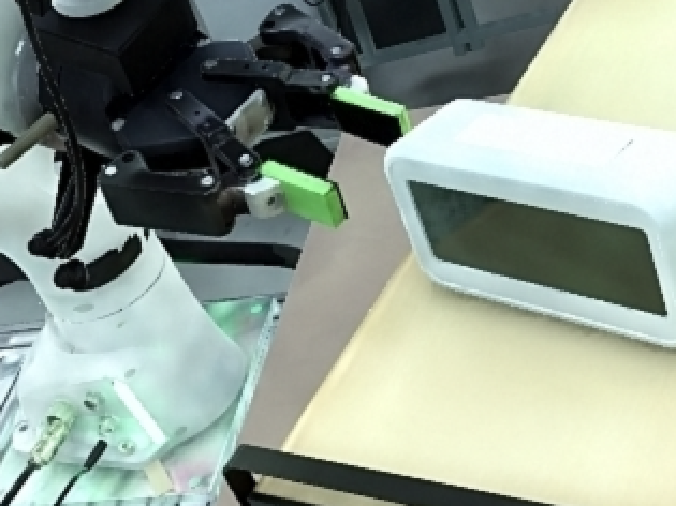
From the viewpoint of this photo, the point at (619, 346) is five hundred eighty-seven millimetres away.
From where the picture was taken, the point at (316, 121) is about seven hundred sixteen millimetres away.
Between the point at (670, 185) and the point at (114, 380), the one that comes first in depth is the point at (670, 185).
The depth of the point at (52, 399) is one thousand three hundred seventy-three millimetres.
